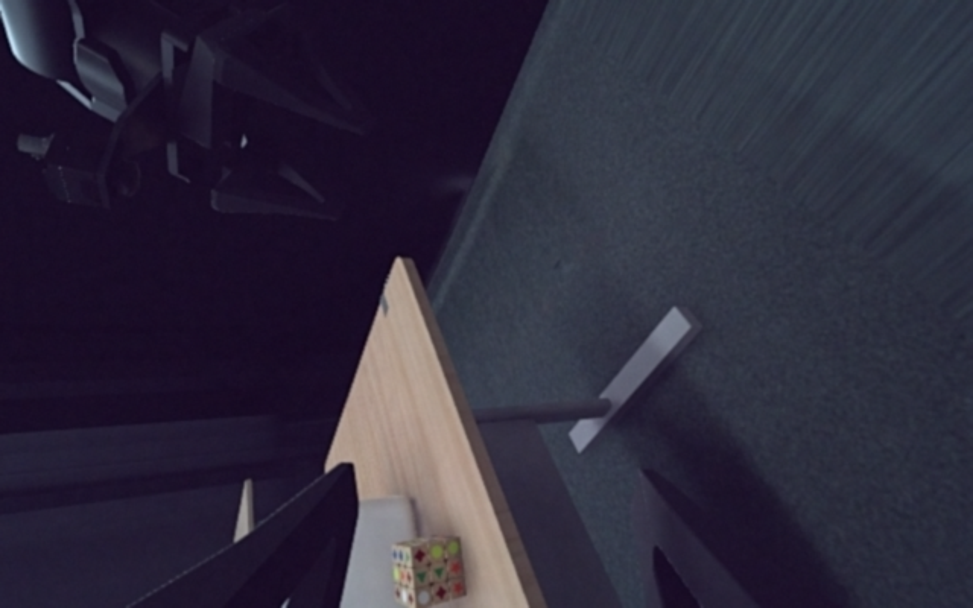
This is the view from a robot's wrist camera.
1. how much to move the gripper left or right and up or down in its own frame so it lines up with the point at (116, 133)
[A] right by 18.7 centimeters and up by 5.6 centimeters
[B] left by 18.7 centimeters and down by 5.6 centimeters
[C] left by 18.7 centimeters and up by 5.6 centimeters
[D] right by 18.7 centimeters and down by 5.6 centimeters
C
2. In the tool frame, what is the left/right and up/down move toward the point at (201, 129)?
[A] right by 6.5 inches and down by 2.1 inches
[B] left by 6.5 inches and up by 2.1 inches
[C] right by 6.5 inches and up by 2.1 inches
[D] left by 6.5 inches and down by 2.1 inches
B
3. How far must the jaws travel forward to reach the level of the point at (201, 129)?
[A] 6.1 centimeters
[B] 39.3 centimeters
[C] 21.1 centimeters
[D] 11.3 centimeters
C
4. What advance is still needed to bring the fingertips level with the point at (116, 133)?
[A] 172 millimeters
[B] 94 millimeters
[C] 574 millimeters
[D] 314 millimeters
A
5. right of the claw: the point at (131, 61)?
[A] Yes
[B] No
B
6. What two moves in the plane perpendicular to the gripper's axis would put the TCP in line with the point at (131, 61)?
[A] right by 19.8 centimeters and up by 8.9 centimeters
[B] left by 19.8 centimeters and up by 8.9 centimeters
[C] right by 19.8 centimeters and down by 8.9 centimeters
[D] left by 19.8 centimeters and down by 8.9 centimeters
B
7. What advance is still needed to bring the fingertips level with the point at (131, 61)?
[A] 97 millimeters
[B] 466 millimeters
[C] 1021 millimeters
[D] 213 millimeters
D
